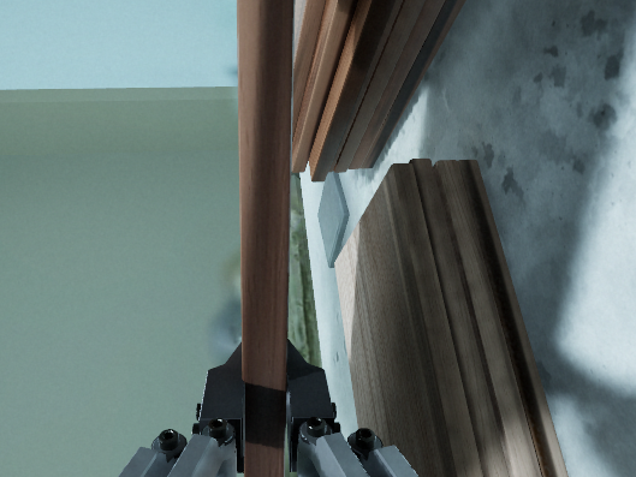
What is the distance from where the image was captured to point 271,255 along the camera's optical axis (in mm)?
143

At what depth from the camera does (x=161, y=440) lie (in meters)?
0.12

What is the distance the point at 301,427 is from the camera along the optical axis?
13.6cm

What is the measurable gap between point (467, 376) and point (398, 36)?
23.5 cm

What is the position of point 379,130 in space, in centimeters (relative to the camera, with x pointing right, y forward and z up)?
(5.6, 47.4, 10.1)

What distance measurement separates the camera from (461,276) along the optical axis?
304 mm

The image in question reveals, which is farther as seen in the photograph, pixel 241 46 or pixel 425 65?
pixel 425 65

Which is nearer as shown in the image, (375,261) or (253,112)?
(253,112)

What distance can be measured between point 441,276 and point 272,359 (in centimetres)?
17.1

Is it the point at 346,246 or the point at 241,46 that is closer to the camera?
the point at 241,46

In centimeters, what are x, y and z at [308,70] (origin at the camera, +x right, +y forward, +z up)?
(-0.9, 41.3, 14.0)

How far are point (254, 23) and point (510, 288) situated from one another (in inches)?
9.29

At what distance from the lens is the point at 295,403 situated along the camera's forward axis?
0.15 metres

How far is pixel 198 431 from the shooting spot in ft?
0.47

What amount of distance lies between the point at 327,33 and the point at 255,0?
248 millimetres

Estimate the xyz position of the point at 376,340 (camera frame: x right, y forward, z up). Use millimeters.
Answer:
(42, 368, -75)

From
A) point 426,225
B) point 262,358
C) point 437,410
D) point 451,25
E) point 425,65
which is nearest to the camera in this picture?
point 262,358

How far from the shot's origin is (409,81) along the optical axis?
413 millimetres

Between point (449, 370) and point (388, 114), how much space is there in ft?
0.84

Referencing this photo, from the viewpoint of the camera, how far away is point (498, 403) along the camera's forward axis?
0.893 feet

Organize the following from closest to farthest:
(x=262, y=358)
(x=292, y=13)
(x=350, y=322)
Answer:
1. (x=292, y=13)
2. (x=262, y=358)
3. (x=350, y=322)

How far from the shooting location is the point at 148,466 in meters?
0.11

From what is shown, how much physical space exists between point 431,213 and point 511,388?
11.0 cm
